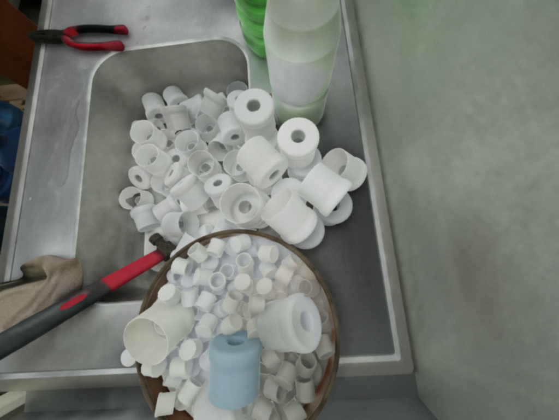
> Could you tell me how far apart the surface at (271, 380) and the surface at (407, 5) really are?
Roughly 48.1 cm.
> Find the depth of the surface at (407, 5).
Approximately 26.9 cm.
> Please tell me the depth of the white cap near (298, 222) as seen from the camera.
Roughly 26.5 cm from the viewpoint.
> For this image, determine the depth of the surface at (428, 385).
The camera is 29.3 cm from the surface at (428, 385).
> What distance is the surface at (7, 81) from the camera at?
159.3 cm, roughly.
